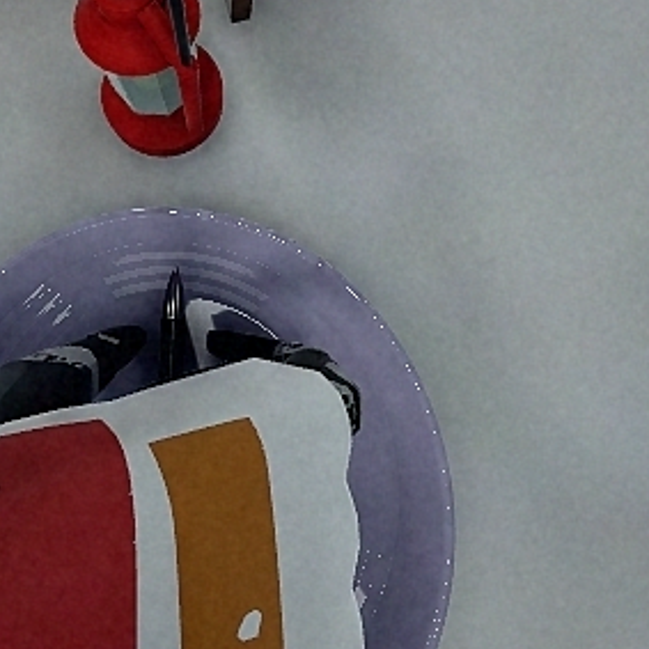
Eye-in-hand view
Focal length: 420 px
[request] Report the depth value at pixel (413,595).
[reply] Approx. 189 millimeters
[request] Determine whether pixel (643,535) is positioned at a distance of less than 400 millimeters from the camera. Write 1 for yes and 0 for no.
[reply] 1
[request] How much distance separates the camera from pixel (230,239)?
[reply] Approx. 161 millimeters
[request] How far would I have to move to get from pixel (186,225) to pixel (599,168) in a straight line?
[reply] Approx. 187 millimeters
